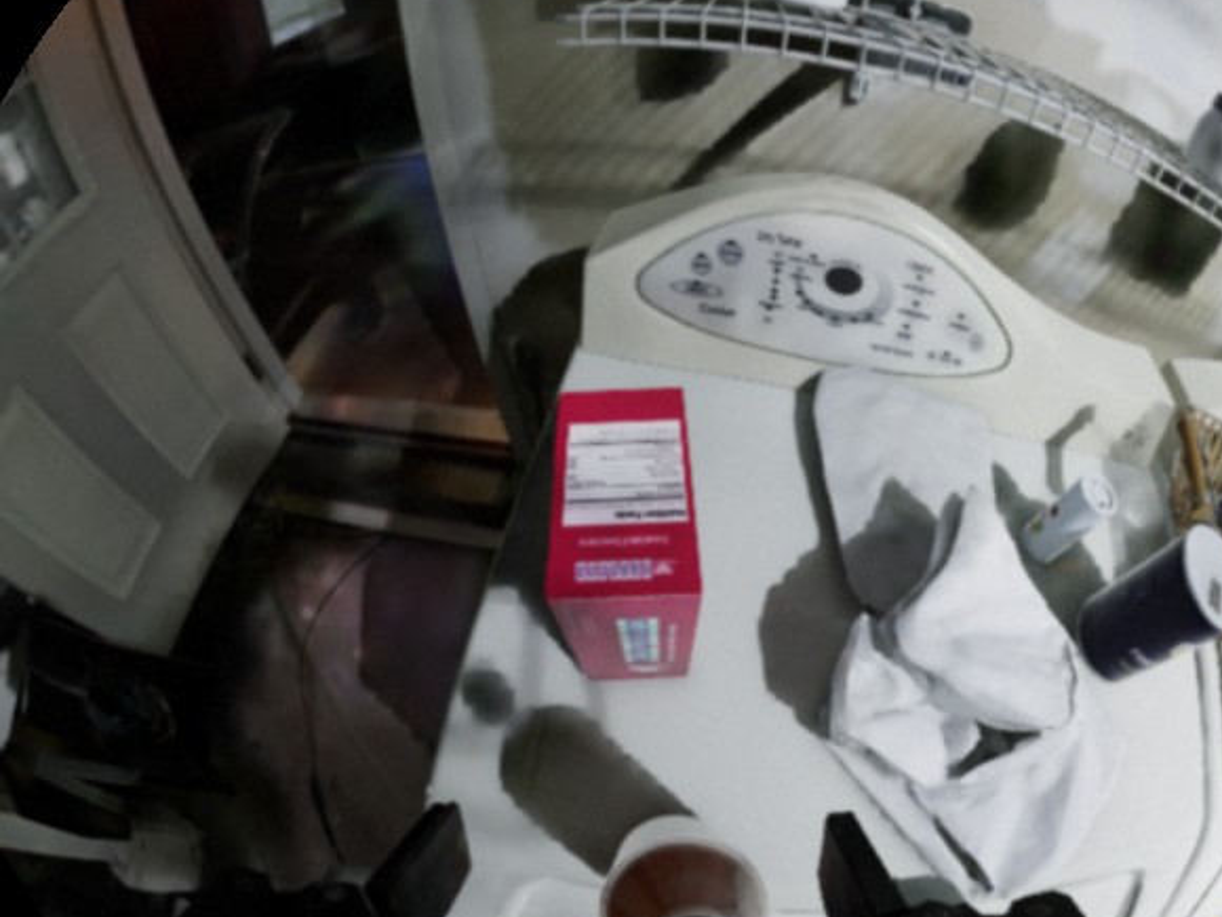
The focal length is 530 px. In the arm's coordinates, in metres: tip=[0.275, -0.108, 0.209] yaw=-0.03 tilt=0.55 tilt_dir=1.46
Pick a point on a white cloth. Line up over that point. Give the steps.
White cloth: pixel (982, 738)
Going straight down, the gripper lands at: (645, 795)
Offset right in the picture ~ 0.228 m
Offset up in the picture ~ 0.016 m
Picture right, in the arm's axes = (cos(yaw), sin(yaw)) = (cos(-0.03), sin(-0.03)) = (1.000, -0.030)
Picture up, in the arm's axes = (-sin(yaw), cos(yaw)) = (0.030, 1.000)
Move = offset right * picture right + offset up * picture up = 0.228 * (1.000, -0.030) + 0.016 * (0.030, 1.000) = (0.228, 0.009) m
Goal = tip + move = (0.275, -0.108) + (0.228, 0.009) = (0.503, -0.099) m
Distance to move = sqrt(0.228**2 + 0.009**2) = 0.228 m
Lined up already (within 0.02 m)? 0.228 >= 0.02, so no
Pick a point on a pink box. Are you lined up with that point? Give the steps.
Pink box: pixel (637, 439)
Going straight down, the gripper lands at: (645, 795)
Offset right in the picture ~ -0.007 m
Offset up in the picture ~ 0.167 m
Picture right, in the arm's axes = (cos(yaw), sin(yaw)) = (cos(-0.03), sin(-0.03)) = (1.000, -0.030)
Picture up, in the arm's axes = (-sin(yaw), cos(yaw)) = (0.030, 1.000)
Move = offset right * picture right + offset up * picture up = -0.007 * (1.000, -0.030) + 0.167 * (0.030, 1.000) = (-0.002, 0.167) m
Goal = tip + move = (0.275, -0.108) + (-0.002, 0.167) = (0.273, 0.059) m
Distance to move = sqrt((-0.002)**2 + 0.167**2) = 0.167 m
Lined up (within 0.02 m)? 0.167 >= 0.02, so no
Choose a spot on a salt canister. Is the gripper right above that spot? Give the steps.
Salt canister: pixel (1210, 587)
Going straight down, the gripper lands at: (645, 795)
Offset right in the picture ~ 0.386 m
Offset up in the picture ~ 0.069 m
Picture right, in the arm's axes = (cos(yaw), sin(yaw)) = (cos(-0.03), sin(-0.03)) = (1.000, -0.030)
Picture up, in the arm's axes = (-sin(yaw), cos(yaw)) = (0.030, 1.000)
Move = offset right * picture right + offset up * picture up = 0.386 * (1.000, -0.030) + 0.069 * (0.030, 1.000) = (0.388, 0.057) m
Goal = tip + move = (0.275, -0.108) + (0.388, 0.057) = (0.663, -0.051) m
Distance to move = sqrt(0.388**2 + 0.057**2) = 0.392 m
Lined up (within 0.02 m)? 0.392 >= 0.02, so no
